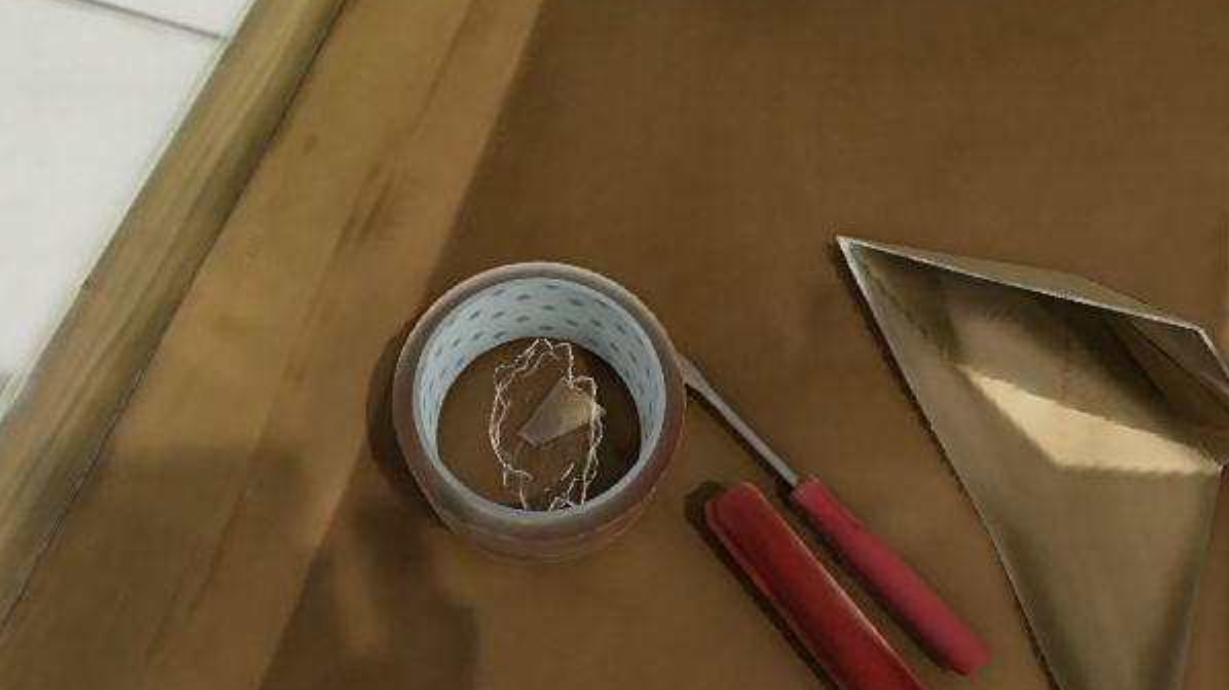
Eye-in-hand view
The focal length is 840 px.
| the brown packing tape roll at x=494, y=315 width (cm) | 10.2 |
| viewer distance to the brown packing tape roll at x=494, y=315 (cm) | 32.2 |
